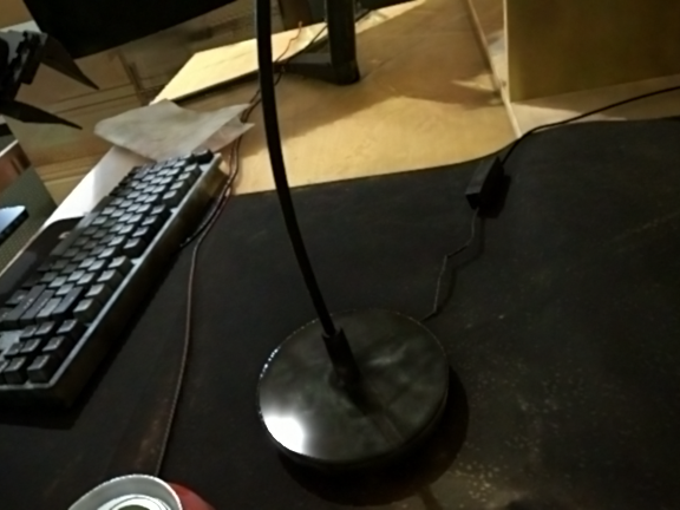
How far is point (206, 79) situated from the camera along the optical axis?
102.4 cm

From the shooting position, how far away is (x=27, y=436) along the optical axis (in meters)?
0.39

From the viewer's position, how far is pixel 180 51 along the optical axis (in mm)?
1833

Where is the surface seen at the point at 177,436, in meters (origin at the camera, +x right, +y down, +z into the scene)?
(-0.109, 0.121, 0.359)

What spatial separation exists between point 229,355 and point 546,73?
0.44 metres

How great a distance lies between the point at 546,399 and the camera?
319mm

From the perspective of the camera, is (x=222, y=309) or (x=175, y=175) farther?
(x=175, y=175)

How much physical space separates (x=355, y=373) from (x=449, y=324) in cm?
8.7

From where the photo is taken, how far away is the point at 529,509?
0.27 m

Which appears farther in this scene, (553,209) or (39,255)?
(39,255)

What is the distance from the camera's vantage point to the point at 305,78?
0.89 meters

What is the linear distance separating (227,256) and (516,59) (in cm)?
36.0

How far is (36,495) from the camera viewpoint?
345 millimetres

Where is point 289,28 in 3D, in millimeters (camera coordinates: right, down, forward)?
(-170, -759, 1824)

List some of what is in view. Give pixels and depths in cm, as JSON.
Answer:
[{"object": "black desk lamp", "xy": [338, 371], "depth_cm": 33.1}, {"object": "red mouse cable", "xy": [191, 283], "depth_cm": 48.9}, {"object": "black inline switch", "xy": [484, 188], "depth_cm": 47.1}, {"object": "white folded sheet", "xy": [135, 128], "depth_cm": 83.1}]

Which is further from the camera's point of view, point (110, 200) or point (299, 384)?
point (110, 200)

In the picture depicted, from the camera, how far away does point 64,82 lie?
207.0 cm

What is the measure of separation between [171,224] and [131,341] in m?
0.14
